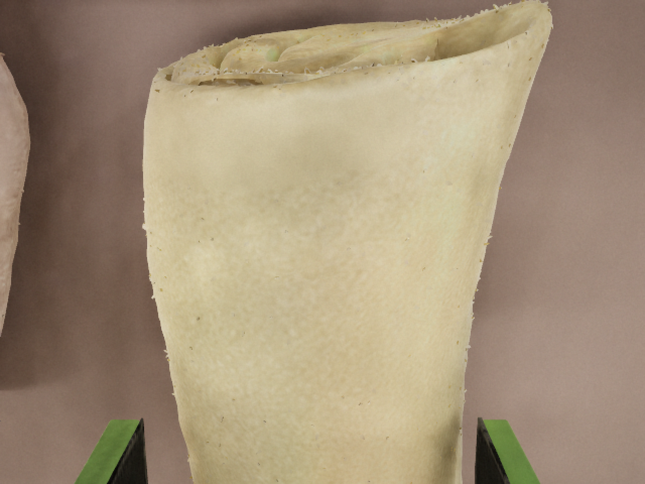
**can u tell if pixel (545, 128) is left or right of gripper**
Right.

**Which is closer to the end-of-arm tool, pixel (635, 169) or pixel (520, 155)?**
Pixel (520, 155).

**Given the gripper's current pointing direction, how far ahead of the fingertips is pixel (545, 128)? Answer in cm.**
5.6 cm.

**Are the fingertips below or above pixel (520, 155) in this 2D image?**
Below.

